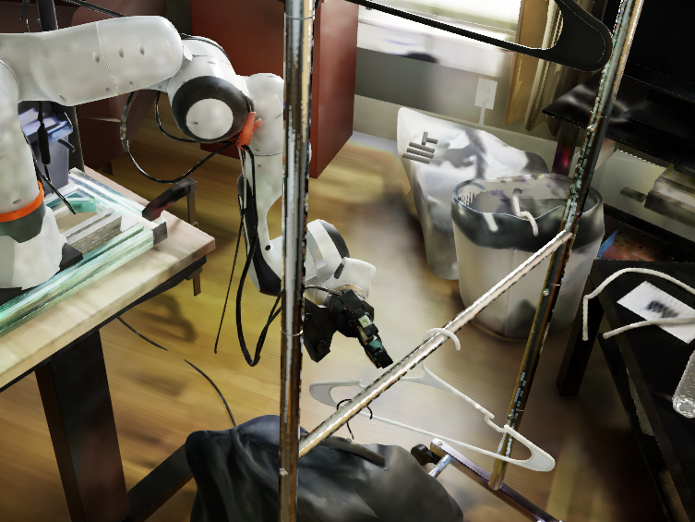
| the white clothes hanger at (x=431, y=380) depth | 1.28m |
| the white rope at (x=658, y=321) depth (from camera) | 1.88m |
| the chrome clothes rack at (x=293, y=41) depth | 0.66m |
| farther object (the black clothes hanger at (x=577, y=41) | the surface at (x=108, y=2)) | the surface at (x=108, y=2) |
